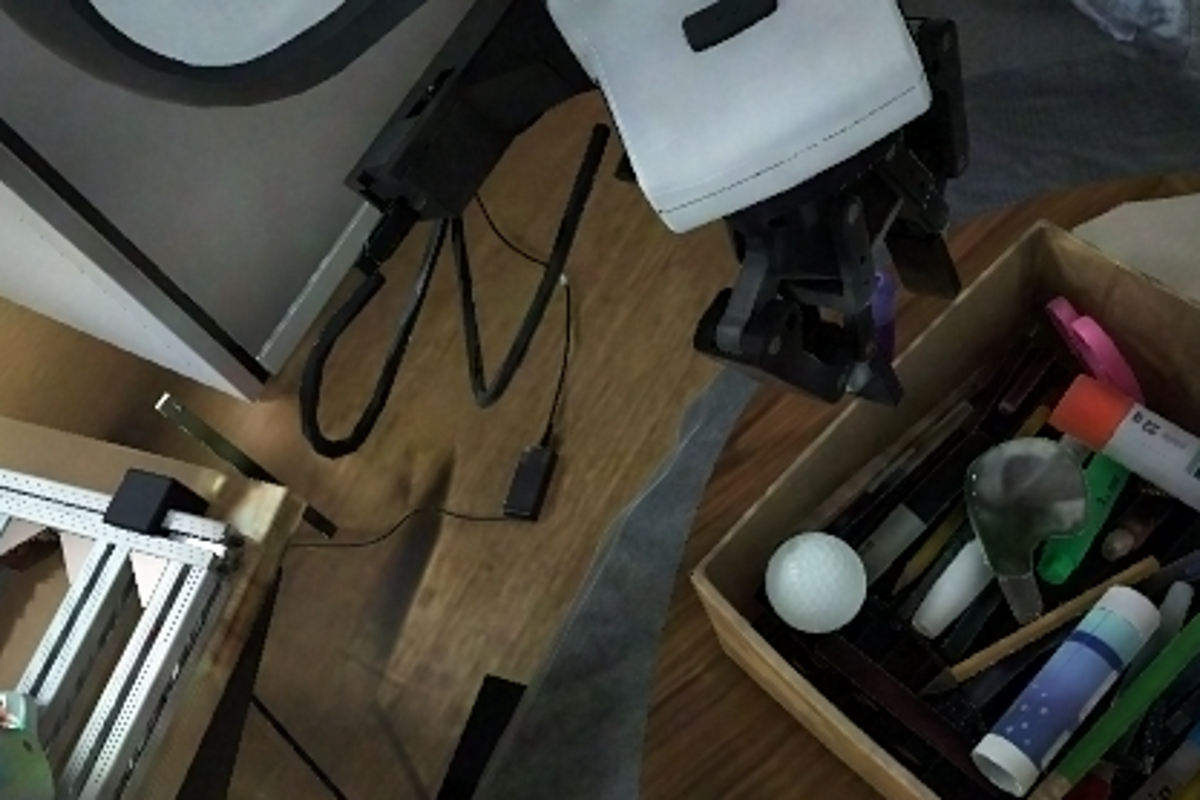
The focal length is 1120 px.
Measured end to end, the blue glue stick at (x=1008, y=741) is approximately 8.1cm.
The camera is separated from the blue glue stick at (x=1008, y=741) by 42.4cm.
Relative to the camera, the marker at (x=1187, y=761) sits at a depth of 43.4cm.
